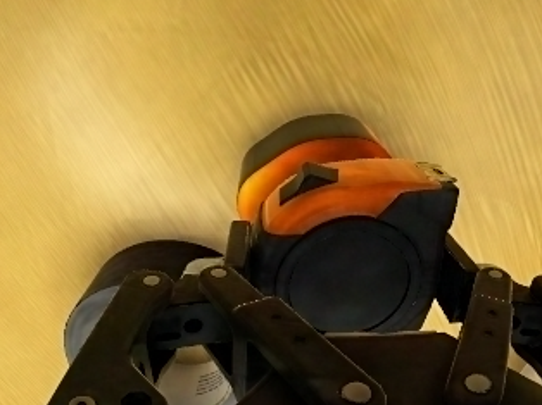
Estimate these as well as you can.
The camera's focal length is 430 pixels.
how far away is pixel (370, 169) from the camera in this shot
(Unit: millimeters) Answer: 145 mm
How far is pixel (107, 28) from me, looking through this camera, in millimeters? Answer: 203 mm
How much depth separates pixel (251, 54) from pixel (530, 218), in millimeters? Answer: 34 mm
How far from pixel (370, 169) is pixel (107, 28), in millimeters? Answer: 158 mm
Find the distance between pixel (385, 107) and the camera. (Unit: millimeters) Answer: 218 mm
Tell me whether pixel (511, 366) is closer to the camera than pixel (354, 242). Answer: Nope
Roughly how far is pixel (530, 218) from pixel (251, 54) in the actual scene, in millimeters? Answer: 203 mm
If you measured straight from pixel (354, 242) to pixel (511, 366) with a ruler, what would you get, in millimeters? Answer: 263 mm
